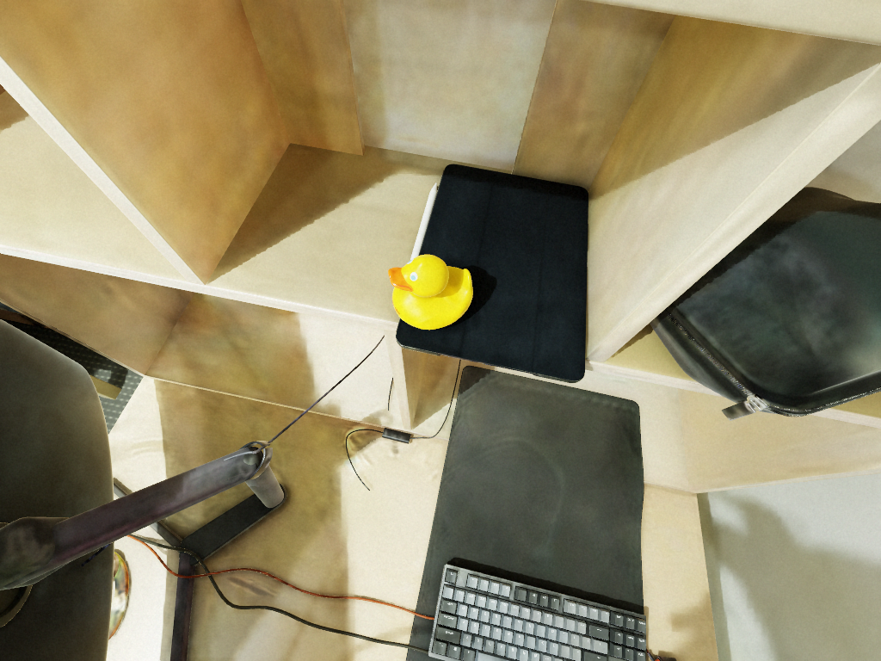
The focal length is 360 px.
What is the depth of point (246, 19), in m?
0.35
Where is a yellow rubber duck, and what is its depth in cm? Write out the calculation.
Location: (438, 305)
Edge pixels: (392, 297), (472, 285)
Size in pixels = sqrt((472 - 392)^2 + (297 - 285)^2) = 81 px
Physical size: about 7.2 cm
Depth = focal length * physical size / size in pixels = 360 * 7.2 / 81 = 32.0 cm
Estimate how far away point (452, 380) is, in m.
0.82
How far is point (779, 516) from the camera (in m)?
0.91
